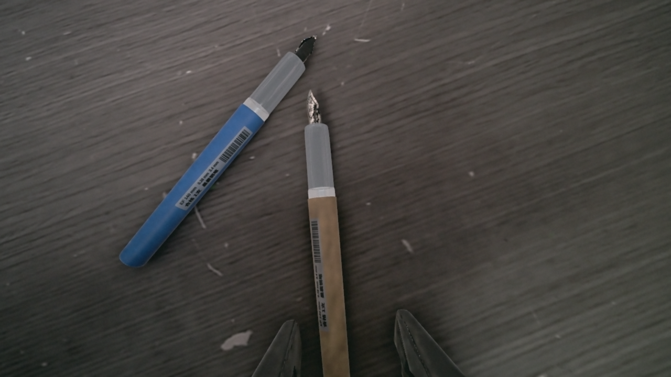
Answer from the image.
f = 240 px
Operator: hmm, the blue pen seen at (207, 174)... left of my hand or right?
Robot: Left
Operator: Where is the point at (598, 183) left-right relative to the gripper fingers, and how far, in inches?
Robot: 4.4 in right
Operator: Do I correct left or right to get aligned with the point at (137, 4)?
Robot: Left
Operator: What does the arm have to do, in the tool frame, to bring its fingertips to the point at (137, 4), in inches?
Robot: 3.9 in left, then 5.0 in up, then 3.3 in forward
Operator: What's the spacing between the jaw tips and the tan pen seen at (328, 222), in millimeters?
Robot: 43 mm
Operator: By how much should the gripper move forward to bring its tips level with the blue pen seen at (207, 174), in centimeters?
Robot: 3.0 cm
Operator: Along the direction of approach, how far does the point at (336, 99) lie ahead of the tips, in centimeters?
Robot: 5.4 cm
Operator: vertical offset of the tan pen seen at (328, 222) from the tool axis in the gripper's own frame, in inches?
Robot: 1.5 in up
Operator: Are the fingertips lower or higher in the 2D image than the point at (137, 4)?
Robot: Lower
